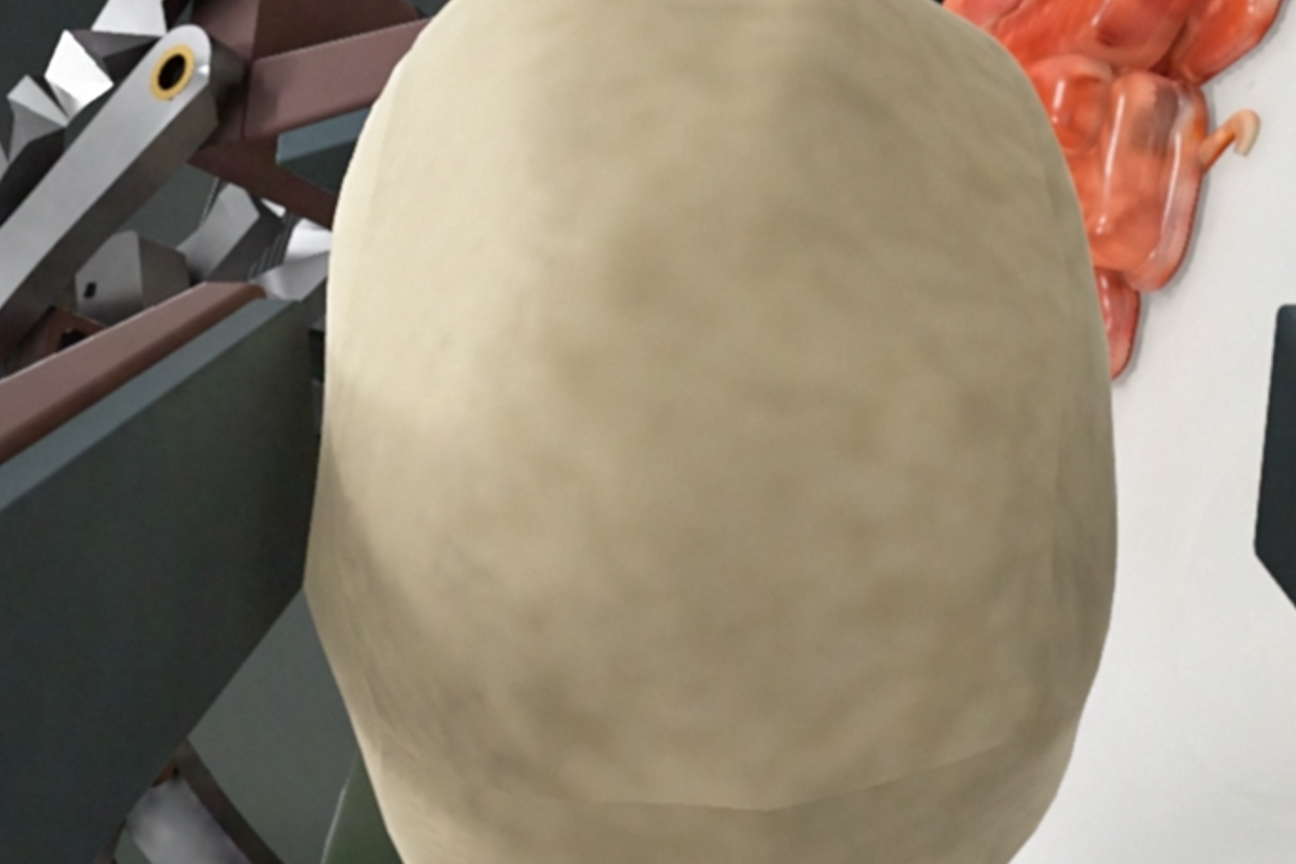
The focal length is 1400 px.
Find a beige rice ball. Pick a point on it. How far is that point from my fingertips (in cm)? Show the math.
Where the fingertips would meet: pixel (795, 394), depth: about 10.9 cm
Beige rice ball: pixel (739, 234), depth: about 7.8 cm
Ahead = object depth - fingertip depth = 7.8 - 10.9 = -3.1 cm
Right of the fingertips: about -0.2 cm
Down from the fingertips: about -1.0 cm
Straight-line distance = sqrt(ahead^2 + right^2 + down^2) = sqrt((-3.1)^2 + (-0.2)^2 + (-1.0)^2) = 3.3 cm
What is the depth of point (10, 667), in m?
0.060
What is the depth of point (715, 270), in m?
0.077
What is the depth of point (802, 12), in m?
0.085
